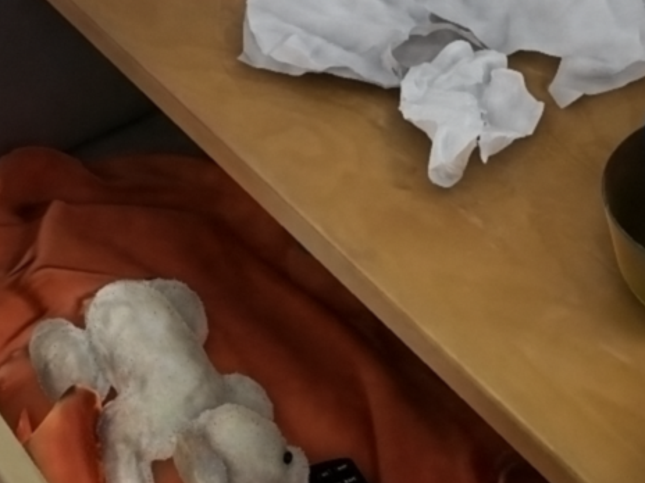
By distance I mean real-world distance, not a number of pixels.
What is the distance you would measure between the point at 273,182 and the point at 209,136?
0.199 feet

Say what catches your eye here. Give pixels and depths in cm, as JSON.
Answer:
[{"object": "white plush toy", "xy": [230, 428], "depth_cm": 88.3}]

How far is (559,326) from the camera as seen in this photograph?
0.743 metres

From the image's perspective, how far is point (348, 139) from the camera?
85.8 centimetres

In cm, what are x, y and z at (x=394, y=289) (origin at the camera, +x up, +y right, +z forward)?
(-2.2, 3.3, 77.1)

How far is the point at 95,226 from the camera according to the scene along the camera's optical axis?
3.616ft

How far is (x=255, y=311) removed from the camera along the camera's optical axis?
41.26 inches

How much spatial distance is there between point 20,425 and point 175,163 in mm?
304

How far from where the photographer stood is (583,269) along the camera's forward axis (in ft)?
2.525

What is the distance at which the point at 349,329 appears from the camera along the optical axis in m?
1.060

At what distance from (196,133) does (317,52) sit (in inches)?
3.09

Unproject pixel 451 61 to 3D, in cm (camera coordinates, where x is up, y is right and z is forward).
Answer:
(9.5, 6.8, 87.3)

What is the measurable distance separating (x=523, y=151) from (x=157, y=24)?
0.241m

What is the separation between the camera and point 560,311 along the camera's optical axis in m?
0.750

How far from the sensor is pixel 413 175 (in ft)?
2.728
